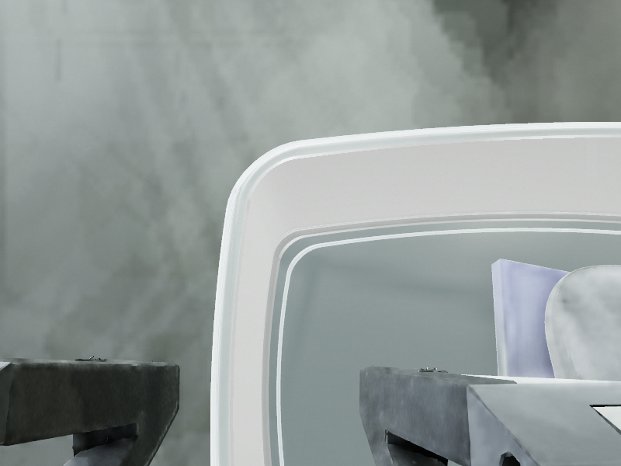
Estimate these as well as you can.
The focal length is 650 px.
* **the spot at pixel (117, 205) distance from lens:** 26 centimetres
* **far object the spot at pixel (549, 459) vs the spot at pixel (360, 46):** the spot at pixel (360, 46)
* **spatial distance the spot at pixel (132, 71) to the spot at pixel (388, 74):** 11 centimetres
* **point-to-point distance the spot at pixel (206, 257)–the spot at pixel (453, 412):** 18 centimetres
